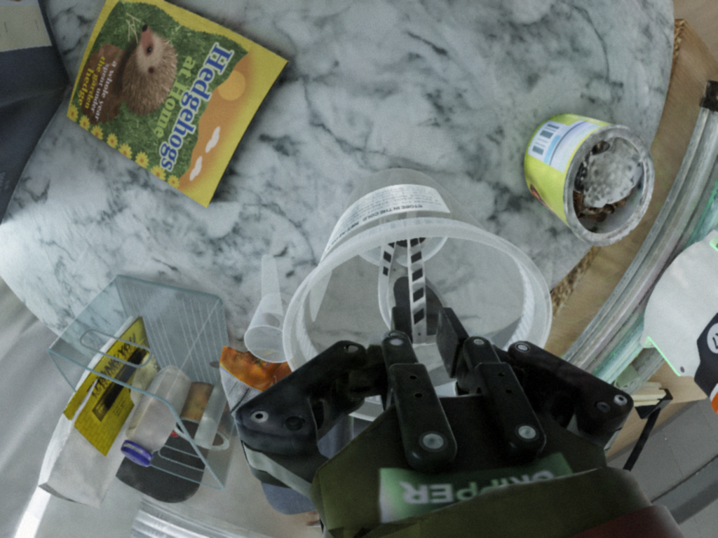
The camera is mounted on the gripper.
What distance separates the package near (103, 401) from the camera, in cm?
Approximately 24.0 cm.
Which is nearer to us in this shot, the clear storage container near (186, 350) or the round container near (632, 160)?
The round container is the nearer one.
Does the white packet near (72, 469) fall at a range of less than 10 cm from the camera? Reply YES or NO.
NO.
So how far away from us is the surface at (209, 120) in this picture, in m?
Approximately 0.191 m.
